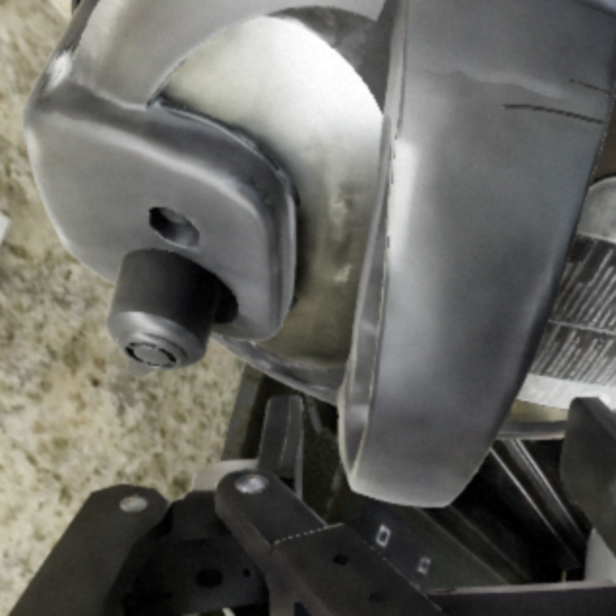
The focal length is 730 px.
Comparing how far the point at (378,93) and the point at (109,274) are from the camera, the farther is the point at (109,274).
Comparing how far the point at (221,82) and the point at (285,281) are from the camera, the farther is the point at (285,281).
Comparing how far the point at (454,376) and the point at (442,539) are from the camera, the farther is the point at (442,539).
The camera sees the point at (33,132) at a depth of 17.8 cm.
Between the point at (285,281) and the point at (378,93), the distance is 6.5 cm.
